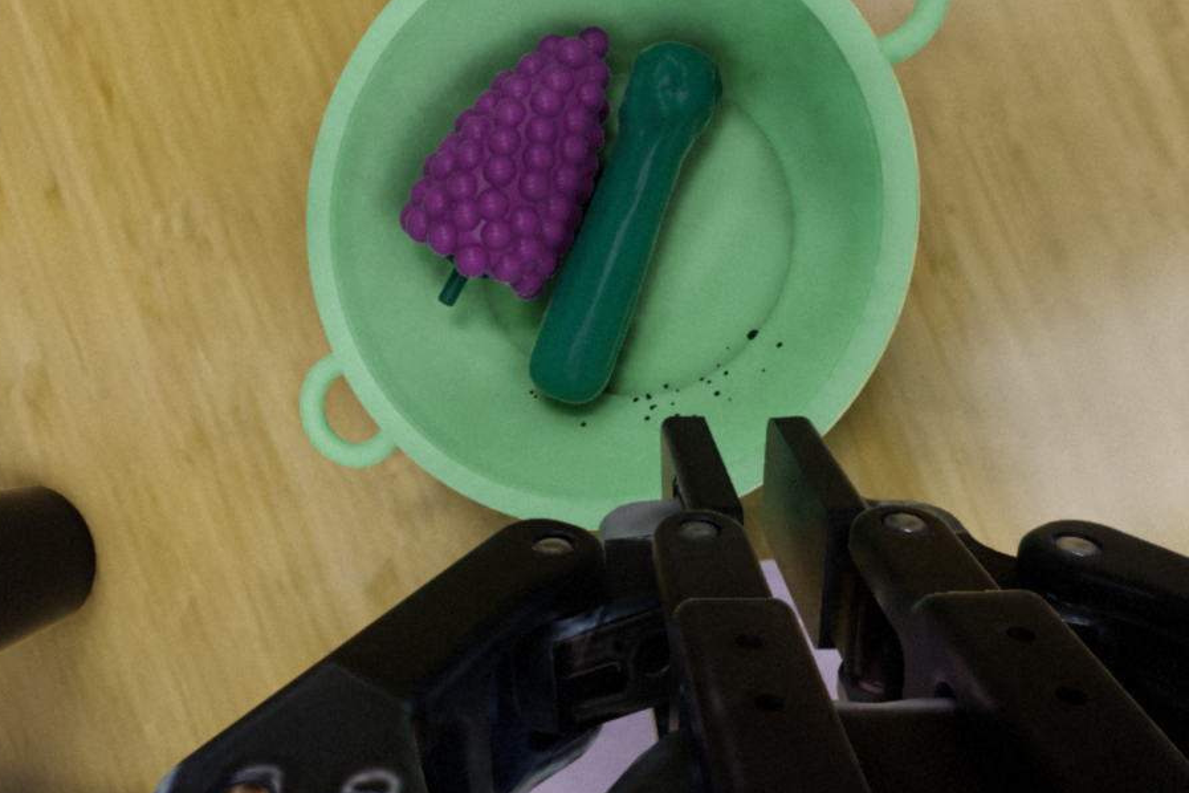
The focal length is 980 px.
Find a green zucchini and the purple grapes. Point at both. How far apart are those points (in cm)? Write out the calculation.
Green zucchini: at (660, 117), depth ≈ 26.3 cm
Purple grapes: at (532, 157), depth ≈ 26.9 cm
Difference in the image plane ≈ 3.6 cm
Depth difference = 26.9 − 26.3 = 0.6 cm
Distance = √(difference in the image plane² + depth difference²) = √(3.6² + 0.6²) = 3.6 cm
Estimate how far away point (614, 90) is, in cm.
29.4
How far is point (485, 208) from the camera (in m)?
0.269
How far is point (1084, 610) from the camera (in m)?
0.112
